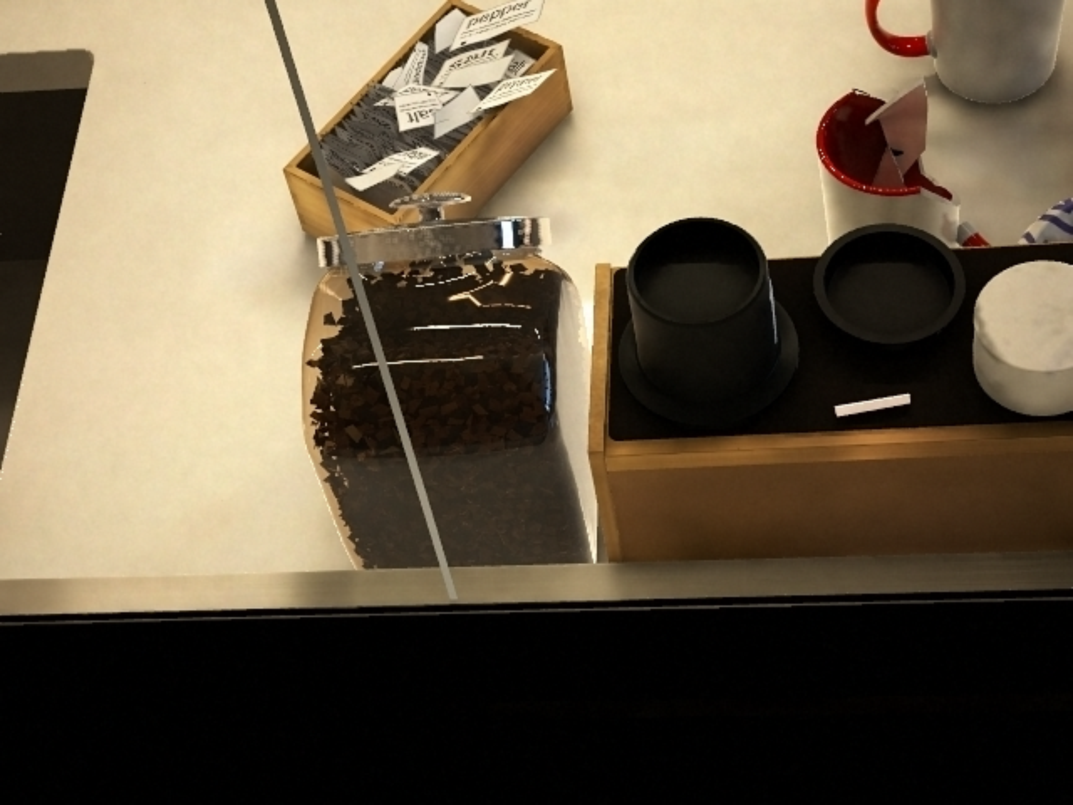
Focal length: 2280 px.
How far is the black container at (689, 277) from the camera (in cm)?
110.7
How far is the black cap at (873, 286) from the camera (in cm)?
111.0
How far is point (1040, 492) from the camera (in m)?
1.119
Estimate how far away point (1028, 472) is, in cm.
110.5
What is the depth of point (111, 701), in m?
1.275
